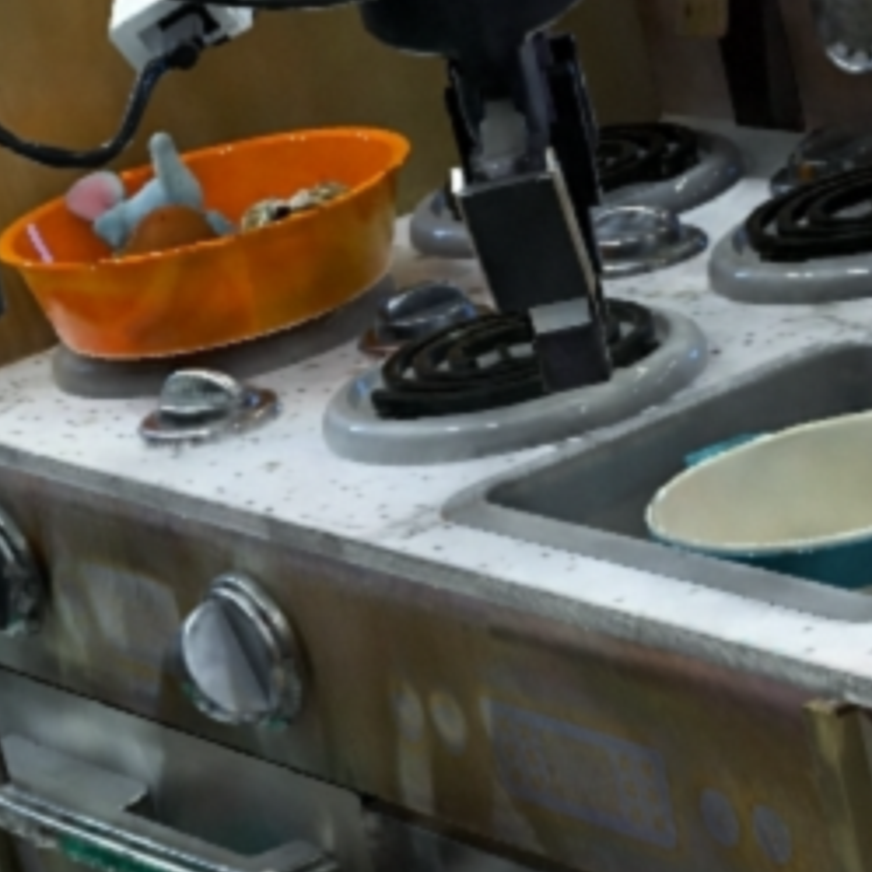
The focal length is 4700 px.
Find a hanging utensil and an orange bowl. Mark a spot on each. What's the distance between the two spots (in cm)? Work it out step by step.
Hanging utensil: at (863, 22), depth ≈ 172.4 cm
Orange bowl: at (54, 257), depth ≈ 179.3 cm
Offset in the image plane ≈ 31.1 cm
Depth offset = 179.3 − 172.4 = 6.9 cm
Total distance = √(offset in the image plane² + depth offset²) = √(31.1² + 6.9²) = 31.9 cm
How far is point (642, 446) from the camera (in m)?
1.539
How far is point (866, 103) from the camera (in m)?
1.853
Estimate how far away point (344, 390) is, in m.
1.629
